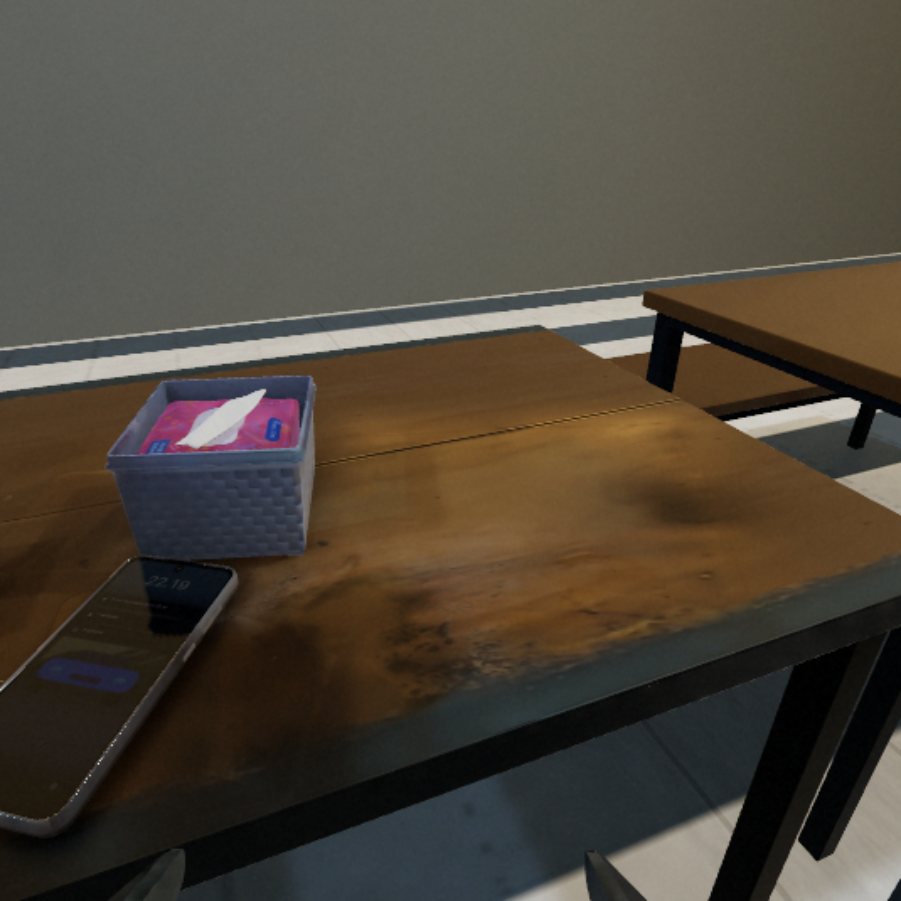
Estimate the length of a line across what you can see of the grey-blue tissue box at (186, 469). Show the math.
Physical size ~ 14.3 cm
Opposite edges: (113, 472), (314, 465)
Size in the image = sqrt((314 - 113)**2 + (472 - 465)**2) = 201 px
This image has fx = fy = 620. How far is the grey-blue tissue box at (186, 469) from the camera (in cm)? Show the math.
Distance = focal length * physical size / size in the image = 620 * 14.3 / 201 = 44.1 cm
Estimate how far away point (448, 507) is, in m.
0.495
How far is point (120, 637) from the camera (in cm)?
35.8
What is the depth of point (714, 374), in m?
1.595
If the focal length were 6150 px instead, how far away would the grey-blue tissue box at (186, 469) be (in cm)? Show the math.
Distance = focal length * physical size / size in the image = 6150 * 14.3 / 201 = 437.5 cm
